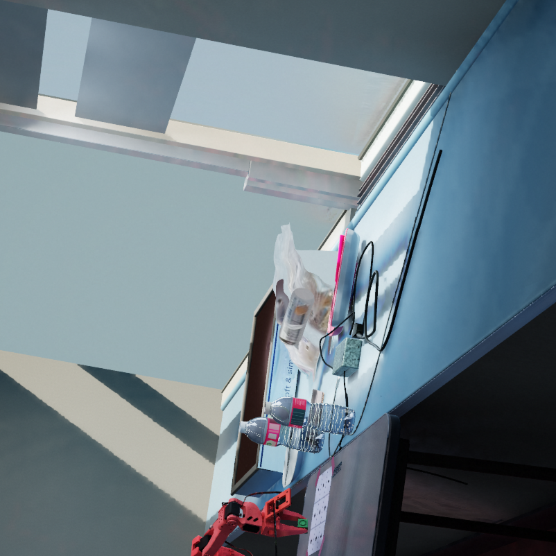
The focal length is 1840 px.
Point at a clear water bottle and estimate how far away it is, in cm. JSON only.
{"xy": [294, 407], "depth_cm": 399.6}
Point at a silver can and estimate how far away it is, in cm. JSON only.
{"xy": [302, 312], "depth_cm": 457.5}
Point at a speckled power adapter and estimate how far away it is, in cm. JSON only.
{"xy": [341, 364], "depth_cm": 408.0}
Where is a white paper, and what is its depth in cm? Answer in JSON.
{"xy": [320, 521], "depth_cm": 397.1}
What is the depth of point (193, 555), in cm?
404.5
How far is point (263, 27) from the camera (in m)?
3.52
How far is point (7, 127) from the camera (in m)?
4.42
